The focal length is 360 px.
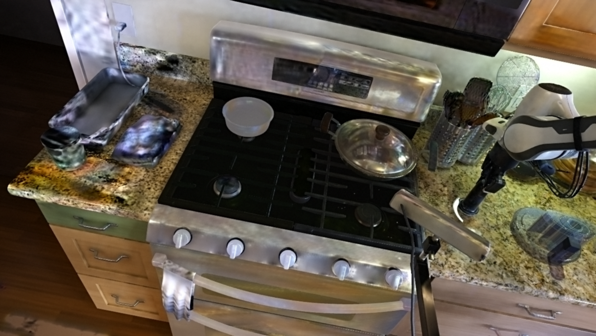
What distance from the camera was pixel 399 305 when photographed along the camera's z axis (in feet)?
3.224

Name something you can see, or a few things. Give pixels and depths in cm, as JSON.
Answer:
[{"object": "domed cookware", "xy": [396, 160], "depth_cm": 110.2}, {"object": "baking tray", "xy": [96, 115], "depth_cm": 122.1}, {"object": "round container", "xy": [235, 112], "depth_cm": 127.8}, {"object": "stove", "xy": [361, 239], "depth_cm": 100.1}, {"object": "flat rectangular packet", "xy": [145, 136], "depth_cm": 114.8}]

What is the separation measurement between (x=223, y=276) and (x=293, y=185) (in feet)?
1.107

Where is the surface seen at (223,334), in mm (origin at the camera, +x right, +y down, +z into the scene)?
(-280, 628, 1376)

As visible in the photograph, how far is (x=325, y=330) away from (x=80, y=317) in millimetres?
1144

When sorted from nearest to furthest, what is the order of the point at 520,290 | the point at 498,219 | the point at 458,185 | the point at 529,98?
the point at 529,98 → the point at 520,290 → the point at 498,219 → the point at 458,185

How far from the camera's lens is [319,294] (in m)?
1.060

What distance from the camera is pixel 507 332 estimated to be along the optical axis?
123.1 cm

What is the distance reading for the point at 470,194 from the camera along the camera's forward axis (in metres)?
1.090

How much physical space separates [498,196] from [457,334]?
19.86 inches

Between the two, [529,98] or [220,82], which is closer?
[529,98]

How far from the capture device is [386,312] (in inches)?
42.74

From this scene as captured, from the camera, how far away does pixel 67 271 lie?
5.783 feet

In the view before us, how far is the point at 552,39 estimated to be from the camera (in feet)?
2.814

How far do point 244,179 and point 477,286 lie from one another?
2.422 feet

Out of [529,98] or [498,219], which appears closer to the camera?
[529,98]

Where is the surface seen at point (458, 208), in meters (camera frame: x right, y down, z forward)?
(0.515, 0.129, 1.170)

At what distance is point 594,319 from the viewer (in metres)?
1.081
